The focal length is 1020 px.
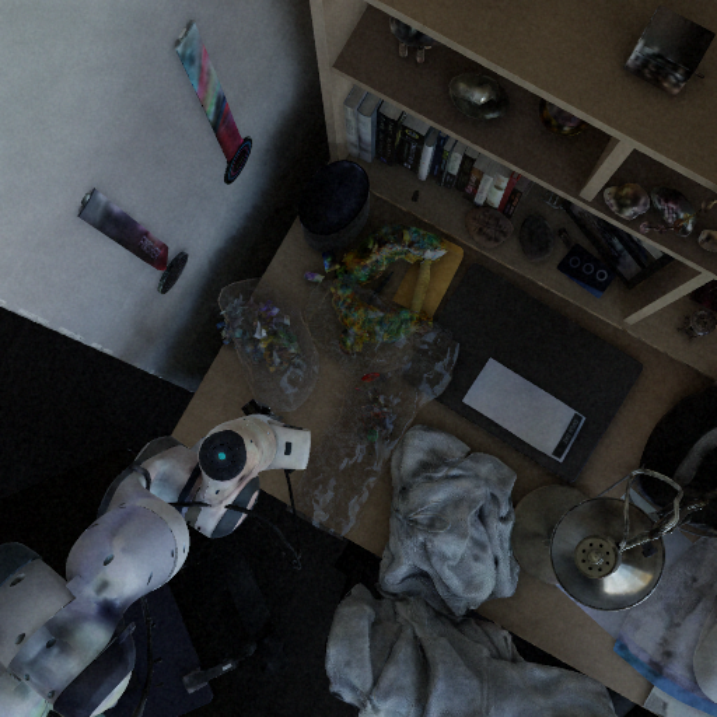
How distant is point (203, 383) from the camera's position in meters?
1.826

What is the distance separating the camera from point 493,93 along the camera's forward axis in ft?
4.382

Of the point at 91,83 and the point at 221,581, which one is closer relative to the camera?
the point at 91,83

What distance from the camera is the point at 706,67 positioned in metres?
1.092

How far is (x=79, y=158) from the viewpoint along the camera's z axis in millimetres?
1101

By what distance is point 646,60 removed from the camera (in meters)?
1.053

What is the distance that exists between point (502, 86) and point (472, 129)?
0.068 m

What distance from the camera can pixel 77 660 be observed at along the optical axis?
1110mm

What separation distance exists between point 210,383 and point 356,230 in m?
0.376

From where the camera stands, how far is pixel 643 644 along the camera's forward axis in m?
1.768

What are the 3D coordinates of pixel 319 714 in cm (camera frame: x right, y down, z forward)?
(-9.4, 87.1, 249.4)

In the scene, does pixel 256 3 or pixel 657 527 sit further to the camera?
pixel 256 3

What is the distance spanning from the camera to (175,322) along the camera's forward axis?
1841 mm

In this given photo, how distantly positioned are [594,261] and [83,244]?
3.134 ft

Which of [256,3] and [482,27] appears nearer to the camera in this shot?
[482,27]

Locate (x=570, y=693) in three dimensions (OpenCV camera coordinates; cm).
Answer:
(33.6, 53.1, 161.4)

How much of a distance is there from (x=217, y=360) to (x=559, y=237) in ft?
2.138
